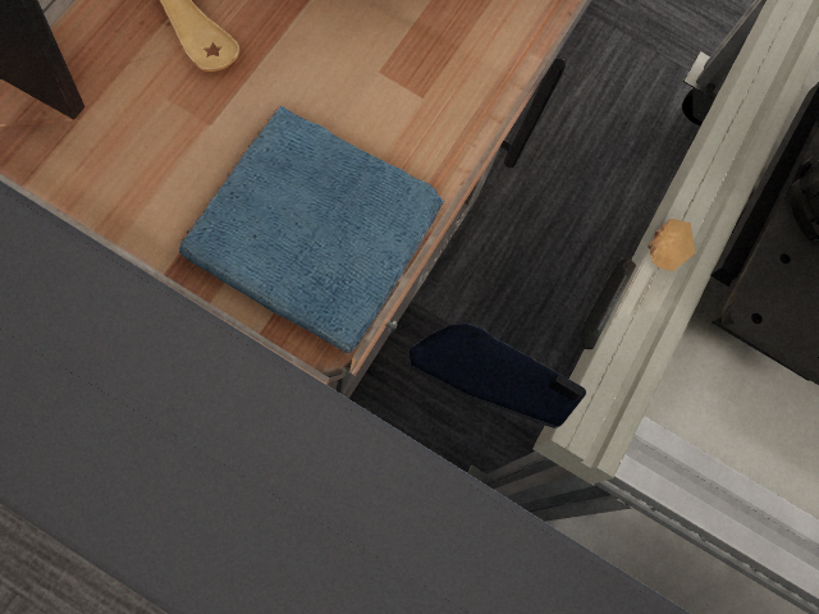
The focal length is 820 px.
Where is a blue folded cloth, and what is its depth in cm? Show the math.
Pixel: (291, 224)
Edge pixels: (227, 172), (399, 277)
Size in the image = sqrt((399 - 227)^2 + (277 - 172)^2) = 202 px
Physical size: about 11.0 cm
Distance from the camera = focal length * physical size / size in the image = 820 * 11.0 / 202 = 44.7 cm
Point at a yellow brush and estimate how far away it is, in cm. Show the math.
Pixel: (192, 31)
Edge pixels: (181, 46), (209, 18)
Size in the image = sqrt((209 - 181)^2 + (46 - 18)^2) = 40 px
Physical size: about 2.4 cm
Distance from the camera = focal length * physical size / size in the image = 820 * 2.4 / 40 = 49.2 cm
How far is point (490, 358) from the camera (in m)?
0.435
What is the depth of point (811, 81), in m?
0.574
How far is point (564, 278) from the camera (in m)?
1.026
